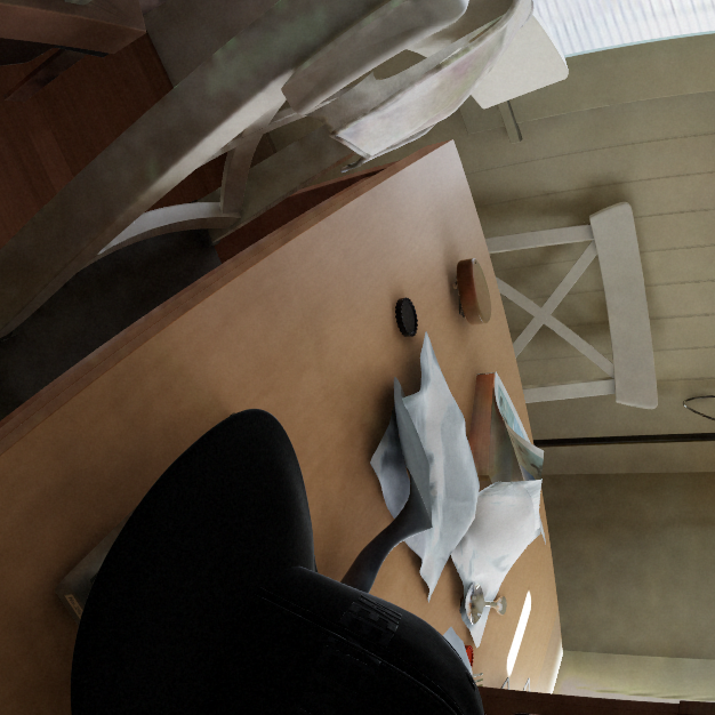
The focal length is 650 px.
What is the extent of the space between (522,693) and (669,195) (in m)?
1.218

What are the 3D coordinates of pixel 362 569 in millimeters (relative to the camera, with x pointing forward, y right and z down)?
(394, 5, 132)

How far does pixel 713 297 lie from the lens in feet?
4.338

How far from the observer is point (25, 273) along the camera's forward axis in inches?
16.32

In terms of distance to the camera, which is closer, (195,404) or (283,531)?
(283,531)

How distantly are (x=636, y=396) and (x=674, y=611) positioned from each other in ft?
1.456

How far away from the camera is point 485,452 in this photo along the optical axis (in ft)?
2.097

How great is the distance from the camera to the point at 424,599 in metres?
0.525

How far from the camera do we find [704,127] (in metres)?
1.177

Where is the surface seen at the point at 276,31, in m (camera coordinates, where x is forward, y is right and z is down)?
(0.285, -0.031, -0.157)

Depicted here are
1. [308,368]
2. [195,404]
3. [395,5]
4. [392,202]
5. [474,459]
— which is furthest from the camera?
[474,459]

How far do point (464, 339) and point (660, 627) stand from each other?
32.99 inches

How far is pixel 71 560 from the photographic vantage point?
0.231 metres

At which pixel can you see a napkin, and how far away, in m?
(444, 460), 0.549 m

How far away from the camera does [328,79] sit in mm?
264

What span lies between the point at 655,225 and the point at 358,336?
110.3cm

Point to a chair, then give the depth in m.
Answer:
(637, 390), 1.305 m

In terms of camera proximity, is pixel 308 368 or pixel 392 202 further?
pixel 392 202

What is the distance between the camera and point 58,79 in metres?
1.155
